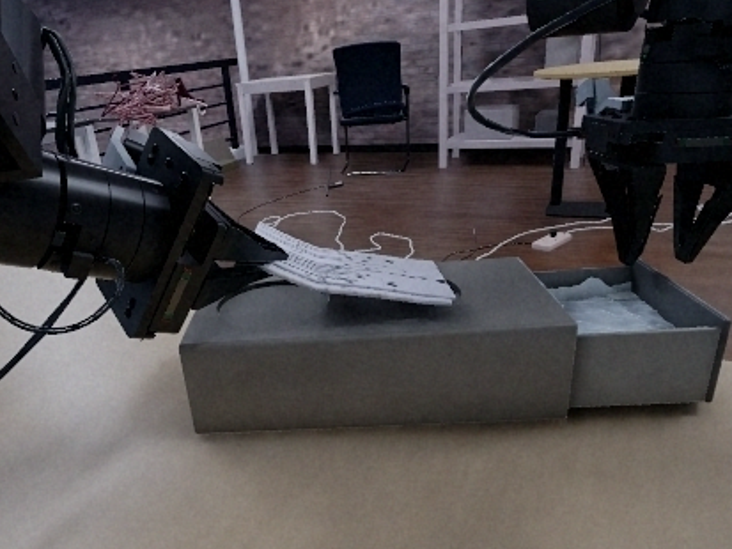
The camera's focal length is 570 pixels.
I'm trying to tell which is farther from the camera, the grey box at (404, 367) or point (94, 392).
point (94, 392)
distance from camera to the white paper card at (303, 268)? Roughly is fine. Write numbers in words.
thirty-seven centimetres
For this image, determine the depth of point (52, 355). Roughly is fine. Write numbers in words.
forty-eight centimetres
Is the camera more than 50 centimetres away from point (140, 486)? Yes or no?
no
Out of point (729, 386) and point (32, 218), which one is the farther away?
point (729, 386)
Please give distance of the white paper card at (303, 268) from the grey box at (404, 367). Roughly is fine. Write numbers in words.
nine centimetres
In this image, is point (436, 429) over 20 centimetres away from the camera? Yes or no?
yes
